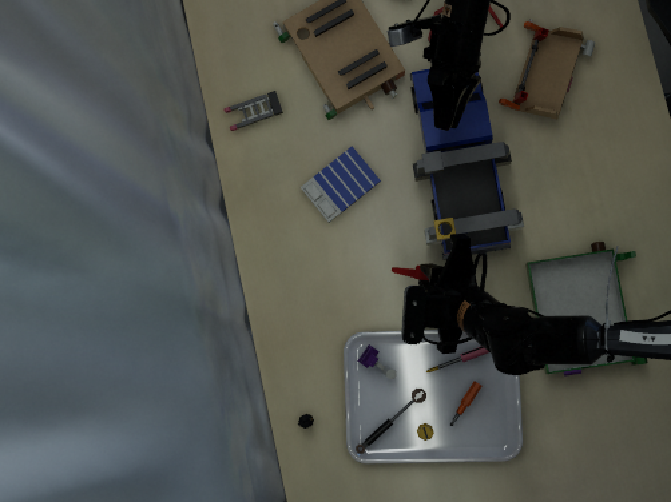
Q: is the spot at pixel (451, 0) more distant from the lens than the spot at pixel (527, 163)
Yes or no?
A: No.
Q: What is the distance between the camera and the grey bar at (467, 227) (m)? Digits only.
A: 1.49
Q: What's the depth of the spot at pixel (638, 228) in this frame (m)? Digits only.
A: 1.58
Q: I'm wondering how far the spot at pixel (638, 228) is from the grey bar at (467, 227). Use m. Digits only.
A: 0.28
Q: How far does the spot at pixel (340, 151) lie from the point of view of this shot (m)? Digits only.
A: 1.64
